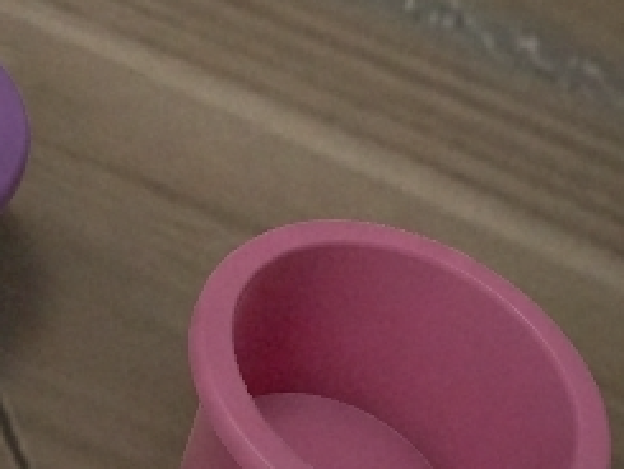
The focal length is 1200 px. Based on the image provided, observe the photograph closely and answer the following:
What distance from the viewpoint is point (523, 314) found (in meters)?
0.197

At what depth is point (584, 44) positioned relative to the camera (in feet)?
1.203

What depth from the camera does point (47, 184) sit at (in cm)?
24.7

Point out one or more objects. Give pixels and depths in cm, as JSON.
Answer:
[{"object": "pink cup", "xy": [385, 383], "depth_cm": 21.7}]

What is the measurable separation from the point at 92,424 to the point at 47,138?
77 mm

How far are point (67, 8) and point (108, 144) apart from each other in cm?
5.2

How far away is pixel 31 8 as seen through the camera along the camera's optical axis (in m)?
0.292

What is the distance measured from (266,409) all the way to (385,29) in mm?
154

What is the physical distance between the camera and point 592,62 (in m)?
0.360

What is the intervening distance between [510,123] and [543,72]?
3.3 centimetres

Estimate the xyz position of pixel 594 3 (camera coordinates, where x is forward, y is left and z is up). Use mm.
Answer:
(389, -86, 72)

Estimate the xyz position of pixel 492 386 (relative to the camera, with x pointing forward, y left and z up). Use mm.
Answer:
(204, -29, -25)

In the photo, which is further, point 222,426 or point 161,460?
point 161,460

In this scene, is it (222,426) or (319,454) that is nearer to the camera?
(222,426)

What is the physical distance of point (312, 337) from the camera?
0.210 m

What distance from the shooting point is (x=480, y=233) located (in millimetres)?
283

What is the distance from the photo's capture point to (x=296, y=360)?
0.213 meters
